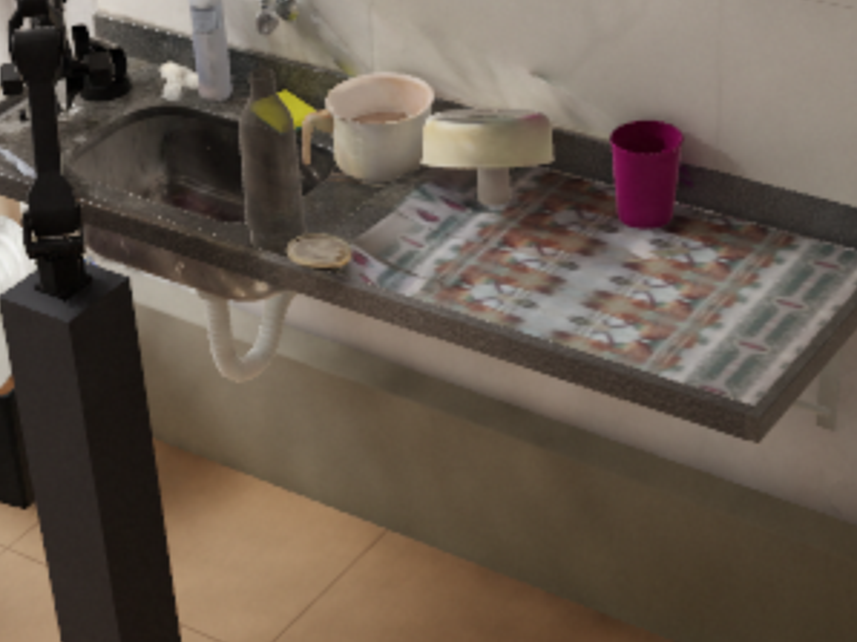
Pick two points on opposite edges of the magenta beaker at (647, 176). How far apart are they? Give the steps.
Actual span ≈ 16.0 cm
Edges: (647, 120), (647, 229)
Apparent span = 229 - 120 = 109 px
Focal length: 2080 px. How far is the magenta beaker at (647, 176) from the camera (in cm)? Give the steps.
Distance from the camera = focal length * actual span / apparent span = 2080 * 16.0 / 109 = 305.3 cm
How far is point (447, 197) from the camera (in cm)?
316.9
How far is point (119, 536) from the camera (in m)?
3.256
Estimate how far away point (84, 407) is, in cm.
309.1
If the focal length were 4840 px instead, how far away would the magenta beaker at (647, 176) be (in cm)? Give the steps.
Distance from the camera = focal length * actual span / apparent span = 4840 * 16.0 / 109 = 710.5 cm
